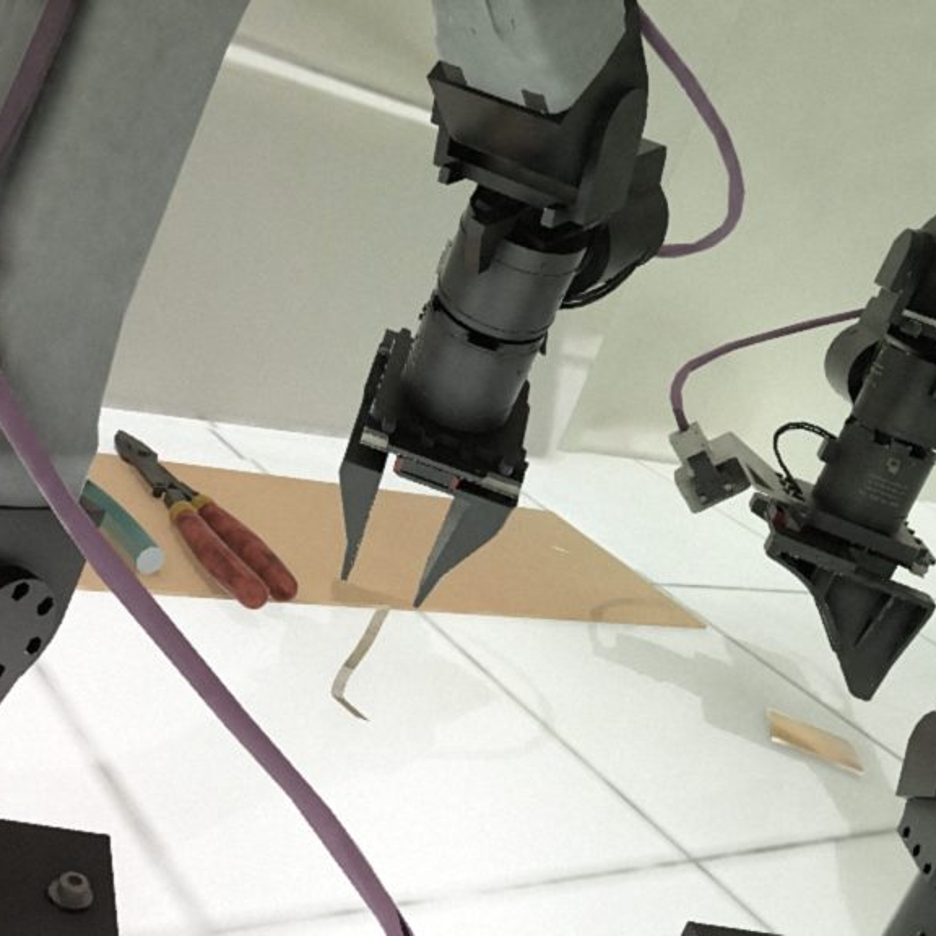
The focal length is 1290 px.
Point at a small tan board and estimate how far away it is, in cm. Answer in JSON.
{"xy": [831, 748], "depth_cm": 84.3}
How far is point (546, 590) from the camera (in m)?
0.94
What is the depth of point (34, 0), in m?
0.33
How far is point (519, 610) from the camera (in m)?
0.89
